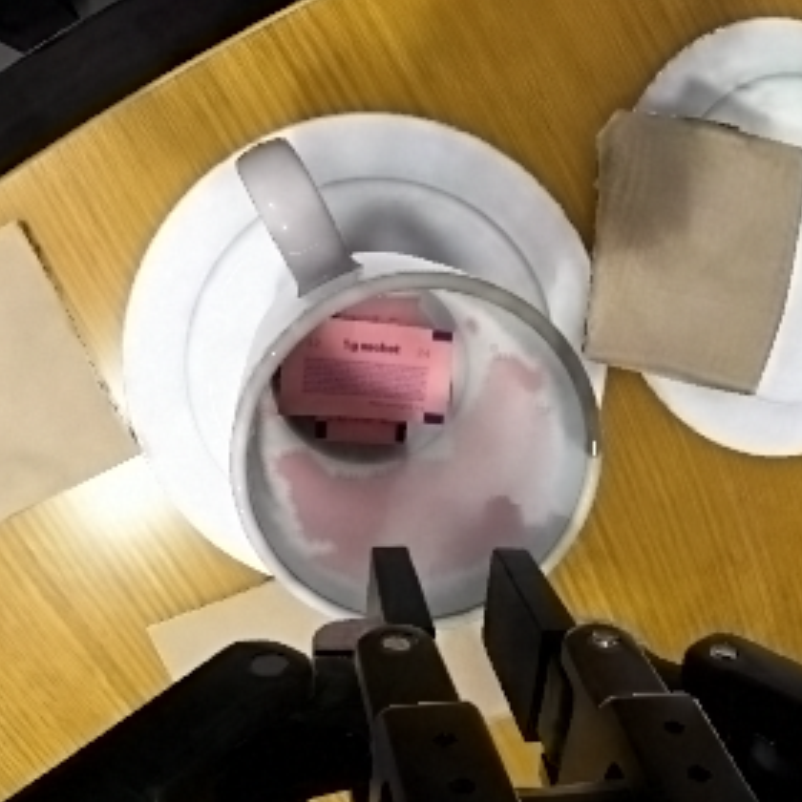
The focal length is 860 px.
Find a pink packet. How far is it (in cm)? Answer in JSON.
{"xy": [365, 350], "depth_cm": 29.9}
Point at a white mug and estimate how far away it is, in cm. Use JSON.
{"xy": [330, 511], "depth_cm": 26.6}
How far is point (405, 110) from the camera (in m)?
0.298
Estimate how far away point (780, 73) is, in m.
0.287
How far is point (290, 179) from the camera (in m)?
0.193
